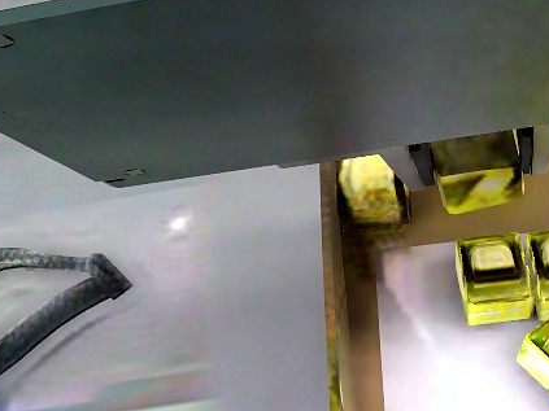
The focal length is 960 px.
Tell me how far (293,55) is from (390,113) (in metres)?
0.04

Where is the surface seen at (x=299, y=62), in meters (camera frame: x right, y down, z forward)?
(0.004, -0.021, 0.143)

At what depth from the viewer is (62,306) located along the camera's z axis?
1.647 feet

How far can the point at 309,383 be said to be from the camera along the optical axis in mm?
448

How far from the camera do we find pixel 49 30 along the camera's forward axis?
0.410 feet

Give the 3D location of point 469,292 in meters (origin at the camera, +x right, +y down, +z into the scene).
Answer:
(0.059, 0.026, 0.288)

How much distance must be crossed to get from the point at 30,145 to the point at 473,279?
0.16 m

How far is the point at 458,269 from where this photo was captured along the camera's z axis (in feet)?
0.98

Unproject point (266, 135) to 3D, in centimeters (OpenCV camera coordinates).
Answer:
(-0.1, -1.3, 17.7)

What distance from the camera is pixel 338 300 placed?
295 mm

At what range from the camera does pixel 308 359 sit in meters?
0.46

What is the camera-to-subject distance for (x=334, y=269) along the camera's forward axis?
298mm

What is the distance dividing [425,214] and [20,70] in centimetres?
21.2

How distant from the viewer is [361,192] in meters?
0.32

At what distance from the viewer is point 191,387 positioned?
45.9 centimetres
